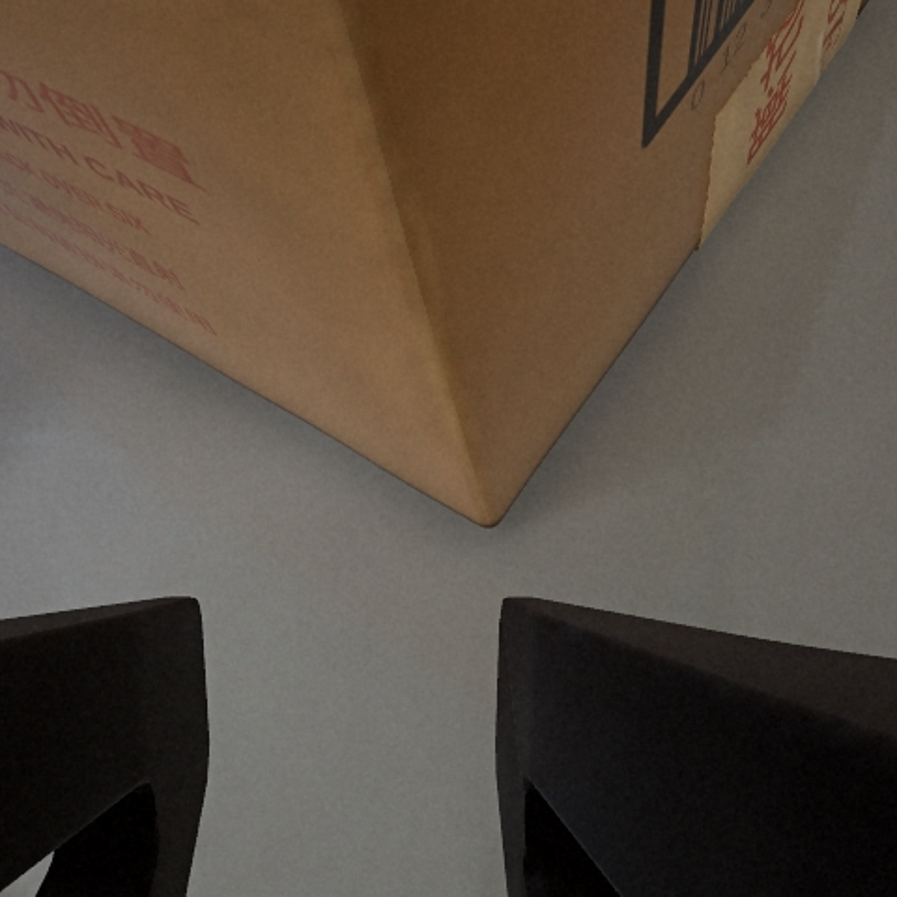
Measured at the fingertips, my distance to pixel (664, 178) is 11.6 cm.
I need to move sideways to line up with pixel (111, 56), and the move is 2.8 cm to the left.
Your fingertips get to pixel (554, 19) if you move the hand 2.0 cm to the right, 5.4 cm up and 4.6 cm forward.
Looking down the gripper's axis, the fingertips are behind pixel (111, 56) by 4.8 cm.
